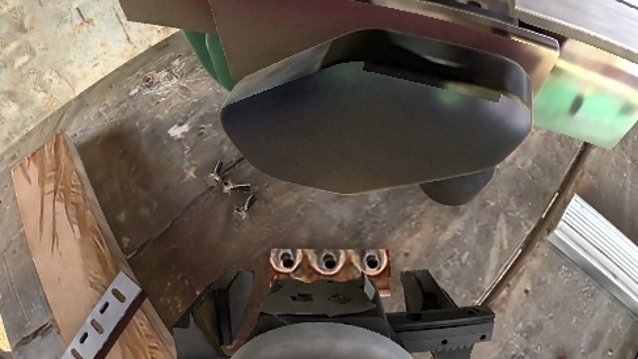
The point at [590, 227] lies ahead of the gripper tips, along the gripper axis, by 2 centimeters.
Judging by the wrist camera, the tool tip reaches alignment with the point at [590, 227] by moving up.
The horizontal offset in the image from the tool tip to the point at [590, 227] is 19 centimeters right.
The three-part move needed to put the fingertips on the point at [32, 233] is 22 centimeters left, 1 centimeter up and 1 centimeter forward.
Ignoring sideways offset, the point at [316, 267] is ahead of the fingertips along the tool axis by 2 centimeters.
